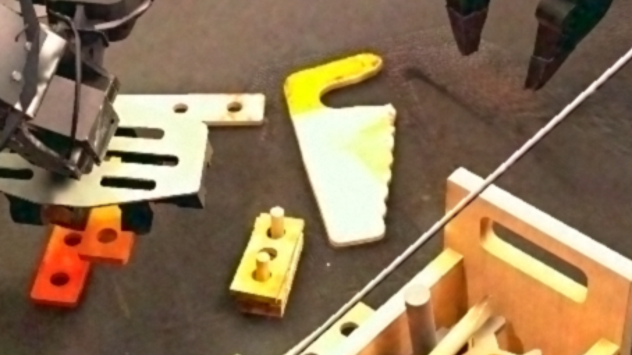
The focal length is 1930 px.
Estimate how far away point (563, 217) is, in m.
1.257
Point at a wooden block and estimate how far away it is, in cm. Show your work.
Position in the image: (244, 284)
Opposite edges: (246, 250), (289, 265)
Size in the image = √((289 - 246)² + (265 - 250)²) = 46 px
Real size ≈ 3.0 cm
Distance = focal length × real size / size in the image = 1930 × 3.0 / 46 = 125.9 cm
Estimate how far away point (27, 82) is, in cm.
94.5
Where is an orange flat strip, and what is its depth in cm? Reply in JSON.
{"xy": [53, 266], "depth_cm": 124.0}
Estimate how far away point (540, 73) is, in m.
1.122
